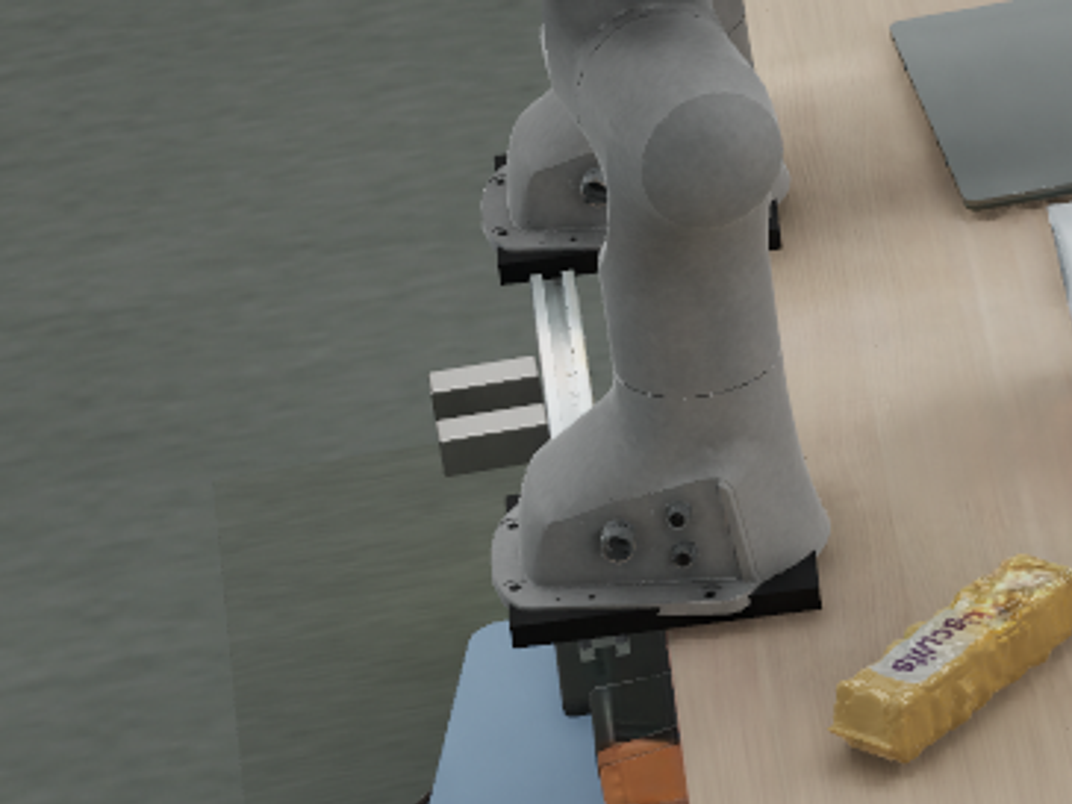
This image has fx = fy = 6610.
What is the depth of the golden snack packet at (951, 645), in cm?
423.0
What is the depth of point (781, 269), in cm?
470.3
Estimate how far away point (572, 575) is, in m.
4.309
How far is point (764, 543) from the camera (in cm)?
429.4
